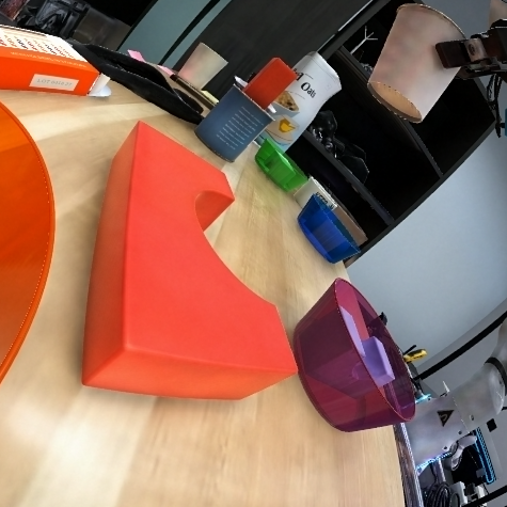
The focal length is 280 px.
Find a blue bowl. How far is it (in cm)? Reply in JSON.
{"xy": [315, 211], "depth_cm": 39.1}
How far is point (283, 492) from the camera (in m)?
0.096
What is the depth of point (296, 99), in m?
0.603
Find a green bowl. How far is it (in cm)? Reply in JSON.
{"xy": [268, 159], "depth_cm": 49.0}
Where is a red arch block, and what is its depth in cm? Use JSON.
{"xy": [191, 336], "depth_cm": 8.0}
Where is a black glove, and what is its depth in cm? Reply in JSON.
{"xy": [100, 60], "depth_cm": 29.2}
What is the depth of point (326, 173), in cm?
150.1
